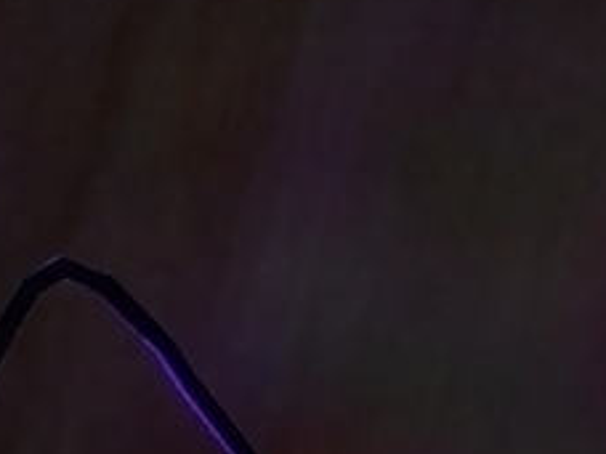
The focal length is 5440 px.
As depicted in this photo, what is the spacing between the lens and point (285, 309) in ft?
7.319

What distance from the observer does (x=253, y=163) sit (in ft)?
7.336

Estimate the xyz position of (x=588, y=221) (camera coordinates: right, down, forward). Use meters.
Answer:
(0.117, -0.002, 2.242)

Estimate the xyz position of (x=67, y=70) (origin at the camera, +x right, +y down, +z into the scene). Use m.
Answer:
(-0.097, -0.064, 2.235)

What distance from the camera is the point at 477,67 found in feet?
7.368

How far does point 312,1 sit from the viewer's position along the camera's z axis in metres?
2.244

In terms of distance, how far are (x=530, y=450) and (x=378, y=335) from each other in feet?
0.255

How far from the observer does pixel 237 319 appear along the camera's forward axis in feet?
7.313

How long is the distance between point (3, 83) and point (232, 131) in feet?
0.315

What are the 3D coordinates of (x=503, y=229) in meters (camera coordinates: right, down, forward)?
(0.082, 0.001, 2.240)

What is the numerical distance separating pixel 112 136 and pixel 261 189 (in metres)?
0.065

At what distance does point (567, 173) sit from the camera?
2.244 metres

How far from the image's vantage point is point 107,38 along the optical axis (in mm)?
2237

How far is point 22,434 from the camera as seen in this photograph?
2219mm

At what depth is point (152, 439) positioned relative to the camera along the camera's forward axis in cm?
222.2
